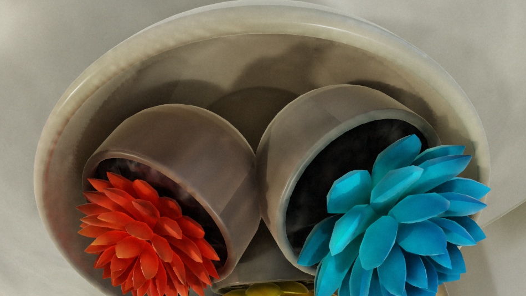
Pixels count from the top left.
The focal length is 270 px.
Relative to the end effector, the point at x=70, y=12 falls on the left.
Along the gripper's pointing direction, the point at x=70, y=12 lies ahead of the fingertips by 3.7 cm.
